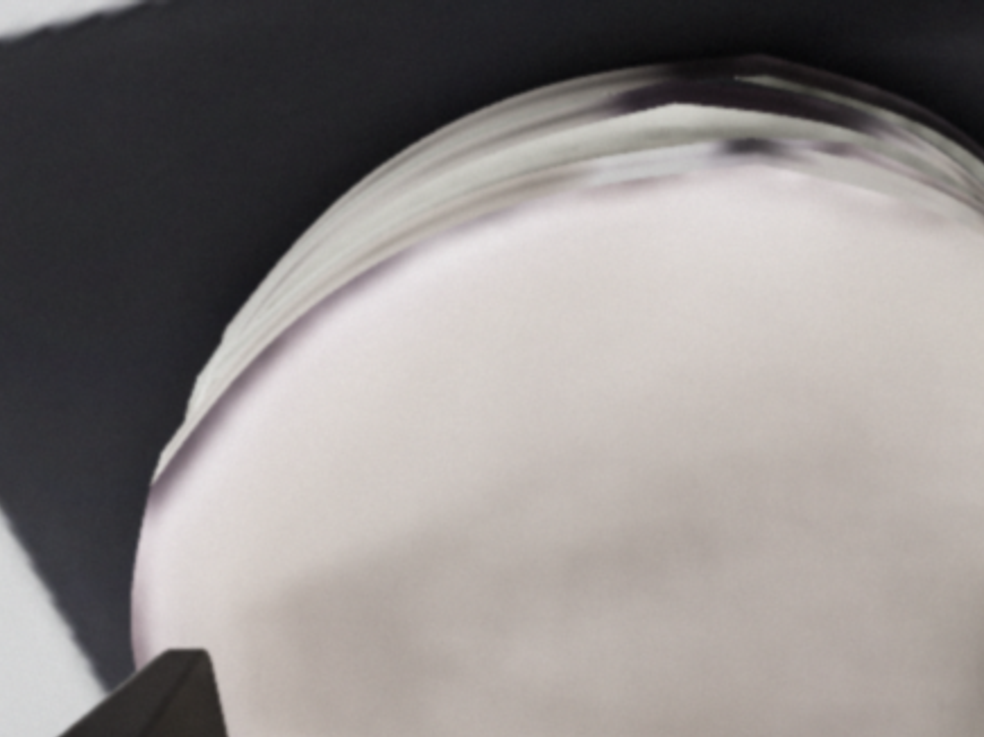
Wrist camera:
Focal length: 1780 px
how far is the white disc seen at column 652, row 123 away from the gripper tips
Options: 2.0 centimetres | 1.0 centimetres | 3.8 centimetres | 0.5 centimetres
3.8 centimetres
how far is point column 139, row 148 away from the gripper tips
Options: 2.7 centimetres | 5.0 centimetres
5.0 centimetres
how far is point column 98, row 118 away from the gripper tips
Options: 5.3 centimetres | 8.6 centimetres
5.3 centimetres
